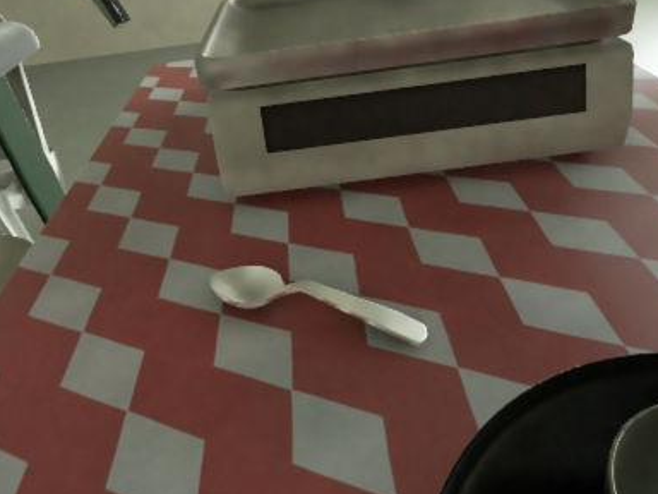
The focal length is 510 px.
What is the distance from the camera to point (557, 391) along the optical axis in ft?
0.54

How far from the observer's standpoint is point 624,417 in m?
0.18

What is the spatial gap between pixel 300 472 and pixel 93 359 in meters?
0.15

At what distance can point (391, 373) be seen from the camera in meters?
0.28

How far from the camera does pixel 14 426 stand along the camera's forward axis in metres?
0.28

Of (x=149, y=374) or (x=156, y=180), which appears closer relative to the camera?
(x=149, y=374)

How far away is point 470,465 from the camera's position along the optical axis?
0.483 ft

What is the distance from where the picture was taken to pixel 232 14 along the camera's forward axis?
52.3 centimetres

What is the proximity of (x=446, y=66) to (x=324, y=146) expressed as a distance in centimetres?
11.2

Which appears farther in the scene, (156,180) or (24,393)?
(156,180)

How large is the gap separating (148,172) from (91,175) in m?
0.06

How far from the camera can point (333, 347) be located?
0.30m

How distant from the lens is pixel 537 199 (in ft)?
1.28

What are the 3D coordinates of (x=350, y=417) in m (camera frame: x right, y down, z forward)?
(0.011, 0.084, 0.259)

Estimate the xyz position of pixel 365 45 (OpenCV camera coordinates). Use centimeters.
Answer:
(2.7, -14.8, 37.1)

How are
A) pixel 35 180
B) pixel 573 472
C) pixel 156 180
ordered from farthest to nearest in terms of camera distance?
pixel 35 180, pixel 156 180, pixel 573 472

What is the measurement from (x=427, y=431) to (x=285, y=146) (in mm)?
240
